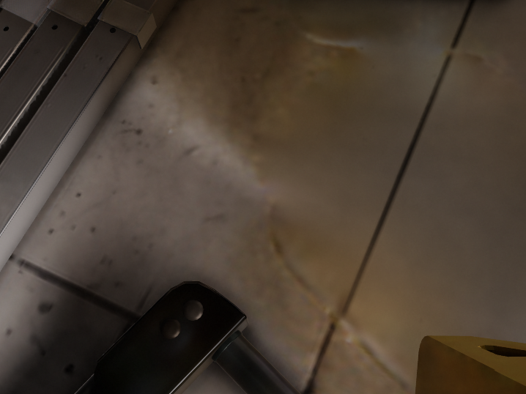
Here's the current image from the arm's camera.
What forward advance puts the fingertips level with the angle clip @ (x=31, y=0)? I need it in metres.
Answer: 0.308 m.
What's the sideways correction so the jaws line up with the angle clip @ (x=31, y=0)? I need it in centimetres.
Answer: 10.1 cm left, more or less.
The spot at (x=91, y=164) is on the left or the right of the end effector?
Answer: Left, judging by the image.
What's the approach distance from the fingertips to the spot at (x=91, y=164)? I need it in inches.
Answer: Roughly 10.7 in.
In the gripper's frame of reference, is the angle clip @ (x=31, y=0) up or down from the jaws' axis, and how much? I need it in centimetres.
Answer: The gripper should go 3.4 cm up.
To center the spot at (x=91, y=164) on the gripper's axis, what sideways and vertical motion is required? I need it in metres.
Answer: It's 0.066 m left and 0.051 m down in the gripper's frame.
